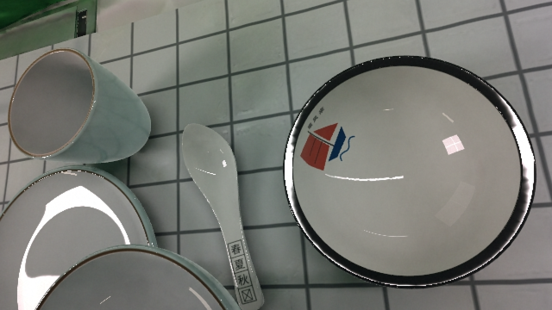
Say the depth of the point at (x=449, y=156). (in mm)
183 mm

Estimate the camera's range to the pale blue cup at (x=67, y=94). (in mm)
244 mm

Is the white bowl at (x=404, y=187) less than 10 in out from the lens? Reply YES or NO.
YES

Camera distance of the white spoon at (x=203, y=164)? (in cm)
23.9 cm

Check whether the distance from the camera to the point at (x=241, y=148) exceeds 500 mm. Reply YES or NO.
NO

